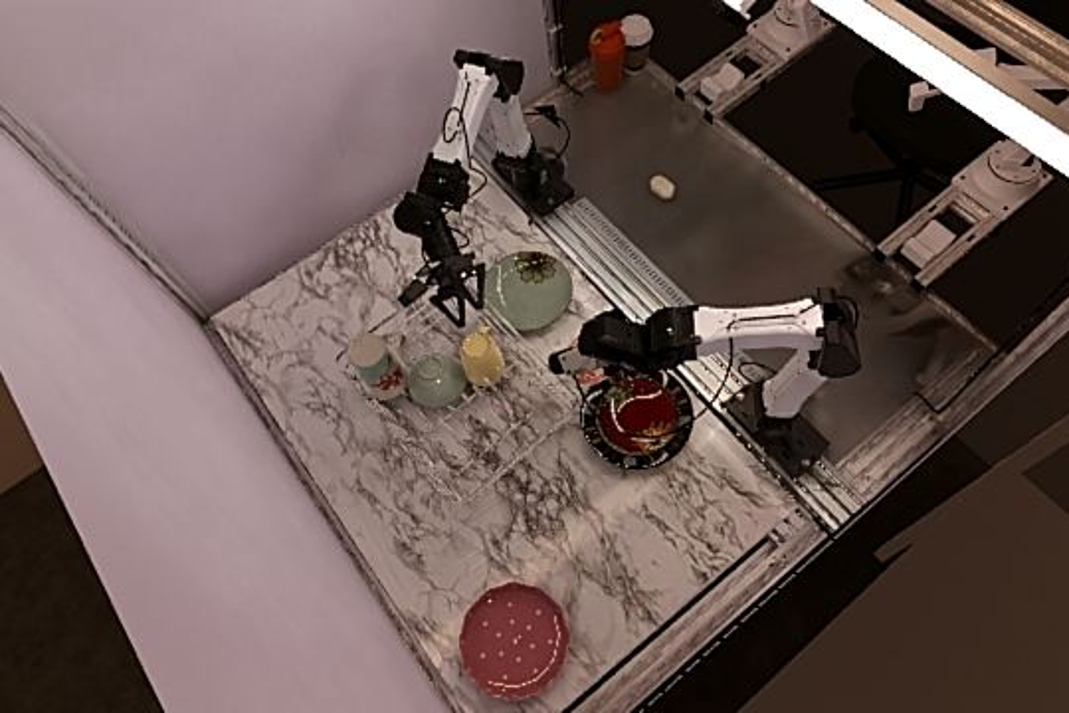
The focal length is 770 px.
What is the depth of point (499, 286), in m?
1.689
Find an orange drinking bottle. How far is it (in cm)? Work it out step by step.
Pixel: (604, 44)
Endpoints: (607, 23), (607, 90)
Size in pixels = 90 - 23 = 67 px
Actual size ≈ 16.7 cm
Depth = focal length * actual size / size in pixels = 770 * 16.7 / 67 = 191.9 cm
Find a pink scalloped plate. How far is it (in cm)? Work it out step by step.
Pixel: (507, 660)
Endpoints: (473, 682), (555, 600)
Size in pixels = sqrt((555 - 473)^2 + (682 - 600)^2) = 116 px
Actual size ≈ 19.5 cm
Depth = focal length * actual size / size in pixels = 770 * 19.5 / 116 = 129.4 cm
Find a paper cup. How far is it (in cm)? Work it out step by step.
Pixel: (636, 60)
Endpoints: (636, 15), (636, 74)
Size in pixels = 74 - 15 = 59 px
Actual size ≈ 13.7 cm
Depth = focal length * actual size / size in pixels = 770 * 13.7 / 59 = 178.8 cm
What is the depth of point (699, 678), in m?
2.026
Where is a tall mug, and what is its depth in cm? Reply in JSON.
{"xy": [371, 351], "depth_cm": 146.1}
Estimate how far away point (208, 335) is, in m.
1.717
